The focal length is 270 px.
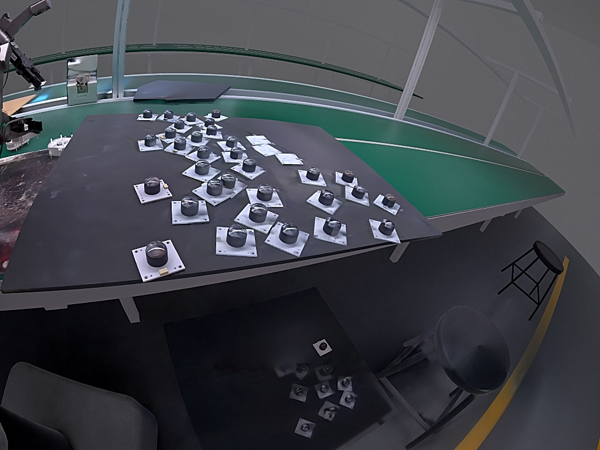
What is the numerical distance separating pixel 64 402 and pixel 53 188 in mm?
610

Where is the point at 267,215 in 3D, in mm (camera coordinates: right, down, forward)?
(-40, -12, 328)

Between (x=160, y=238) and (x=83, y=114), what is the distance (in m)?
0.731

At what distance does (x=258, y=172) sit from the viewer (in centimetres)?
40.6

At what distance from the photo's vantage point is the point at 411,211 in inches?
17.60

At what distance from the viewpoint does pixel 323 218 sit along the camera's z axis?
356 millimetres

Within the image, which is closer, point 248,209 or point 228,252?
point 228,252

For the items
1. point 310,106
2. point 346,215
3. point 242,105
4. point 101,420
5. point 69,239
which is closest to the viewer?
point 69,239

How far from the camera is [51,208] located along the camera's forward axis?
0.221 meters

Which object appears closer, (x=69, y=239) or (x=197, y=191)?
(x=69, y=239)

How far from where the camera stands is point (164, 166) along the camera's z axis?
35.3 centimetres

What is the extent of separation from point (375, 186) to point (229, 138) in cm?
28.0

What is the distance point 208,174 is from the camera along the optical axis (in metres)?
0.362

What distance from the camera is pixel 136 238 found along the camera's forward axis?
23.8cm

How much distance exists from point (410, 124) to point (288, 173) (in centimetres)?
132.4

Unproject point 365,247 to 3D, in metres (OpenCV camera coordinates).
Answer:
(0.083, 0.029, 0.334)

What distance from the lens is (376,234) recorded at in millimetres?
355
